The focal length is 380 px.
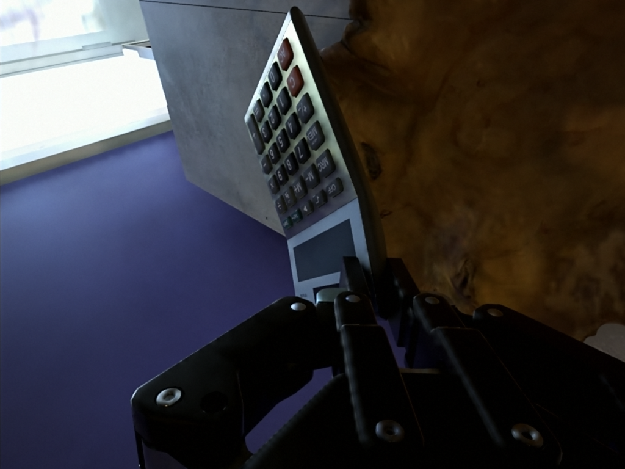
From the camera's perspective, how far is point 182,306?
0.394m

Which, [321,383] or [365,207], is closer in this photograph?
[365,207]

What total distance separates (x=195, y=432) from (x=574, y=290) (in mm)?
201

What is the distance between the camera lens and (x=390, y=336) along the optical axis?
34.9cm

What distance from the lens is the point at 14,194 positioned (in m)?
0.623

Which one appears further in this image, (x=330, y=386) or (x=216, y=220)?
(x=216, y=220)

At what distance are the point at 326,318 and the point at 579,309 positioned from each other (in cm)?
15.0

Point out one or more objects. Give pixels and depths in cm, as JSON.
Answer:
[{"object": "grey calculator", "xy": [337, 208], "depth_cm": 17.8}]

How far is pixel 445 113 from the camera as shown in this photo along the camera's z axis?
0.220m

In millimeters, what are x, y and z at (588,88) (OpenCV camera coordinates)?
(125, -66, 171)

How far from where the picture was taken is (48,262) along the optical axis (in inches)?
18.38

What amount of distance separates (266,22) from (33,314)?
371mm

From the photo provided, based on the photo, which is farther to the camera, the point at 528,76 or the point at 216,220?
the point at 216,220

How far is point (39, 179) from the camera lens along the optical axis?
0.666 m

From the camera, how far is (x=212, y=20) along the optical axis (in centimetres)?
34.4

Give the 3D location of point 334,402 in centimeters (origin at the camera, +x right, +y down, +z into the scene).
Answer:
(0.5, 3.7, 8.4)

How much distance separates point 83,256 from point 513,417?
20.34 inches

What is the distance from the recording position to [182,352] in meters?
0.347
